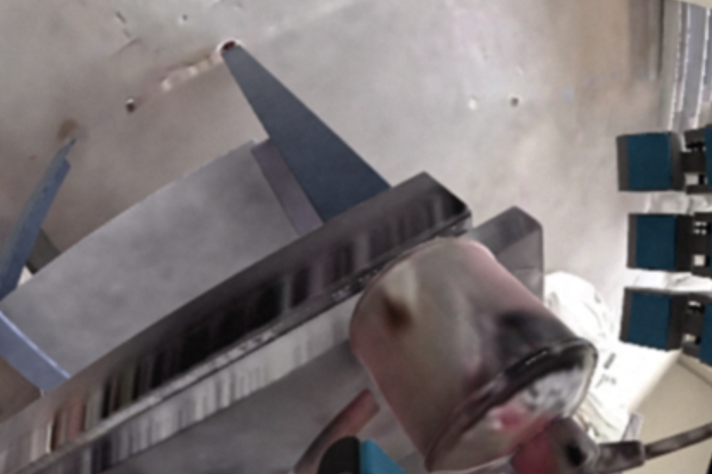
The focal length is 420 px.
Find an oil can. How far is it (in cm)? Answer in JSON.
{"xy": [455, 345], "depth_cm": 13.2}
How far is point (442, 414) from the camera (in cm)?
12.4
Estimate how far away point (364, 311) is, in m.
0.164
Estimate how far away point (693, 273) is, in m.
0.147
